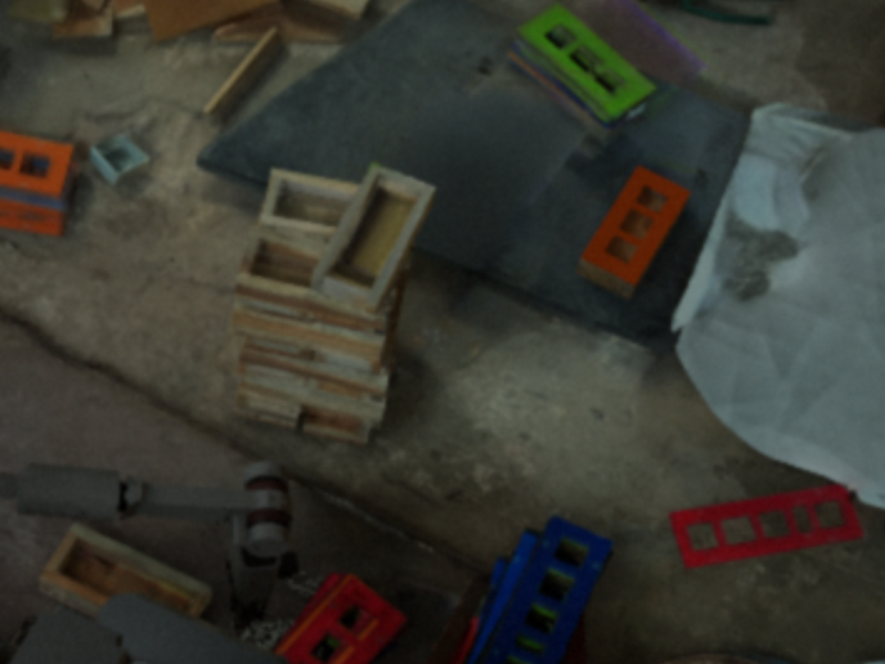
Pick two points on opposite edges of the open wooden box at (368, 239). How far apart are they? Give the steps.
Actual size ~ 8.5 cm
Edges: (339, 224), (404, 257)
Apparent size = sqrt((404 - 339)**2 + (257 - 224)**2) = 73 px
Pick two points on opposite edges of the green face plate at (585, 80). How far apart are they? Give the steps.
Actual size ~ 19.7 cm
Edges: (534, 15), (636, 104)
Apparent size = sqrt((636 - 534)**2 + (104 - 15)**2) = 135 px
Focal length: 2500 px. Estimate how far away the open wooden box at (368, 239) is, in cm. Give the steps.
Depth = focal length * actual size / apparent size = 2500 * 8.5 / 73 = 291.1 cm
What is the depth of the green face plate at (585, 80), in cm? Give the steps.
Depth = focal length * actual size / apparent size = 2500 * 19.7 / 135 = 364.8 cm
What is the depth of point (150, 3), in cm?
341.8
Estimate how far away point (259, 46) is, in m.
3.451
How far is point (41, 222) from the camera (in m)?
3.234
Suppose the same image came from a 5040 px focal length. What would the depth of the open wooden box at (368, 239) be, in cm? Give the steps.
Depth = focal length * actual size / apparent size = 5040 * 8.5 / 73 = 586.8 cm
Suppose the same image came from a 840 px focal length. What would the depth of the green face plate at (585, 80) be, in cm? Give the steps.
Depth = focal length * actual size / apparent size = 840 * 19.7 / 135 = 122.6 cm
